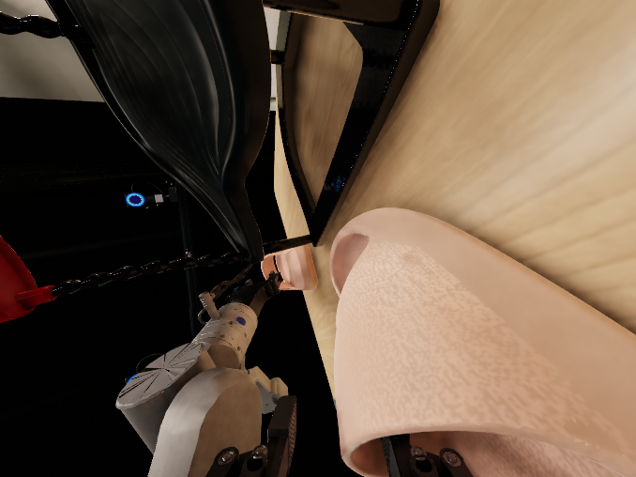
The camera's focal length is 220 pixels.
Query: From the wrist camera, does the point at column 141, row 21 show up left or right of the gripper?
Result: left
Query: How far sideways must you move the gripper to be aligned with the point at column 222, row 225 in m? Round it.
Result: left by 0.15 meters
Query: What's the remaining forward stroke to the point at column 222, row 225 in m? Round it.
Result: 0.20 meters
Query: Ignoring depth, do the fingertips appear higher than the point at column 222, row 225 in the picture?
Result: no
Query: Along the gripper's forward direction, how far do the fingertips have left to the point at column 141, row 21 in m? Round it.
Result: 0.03 meters
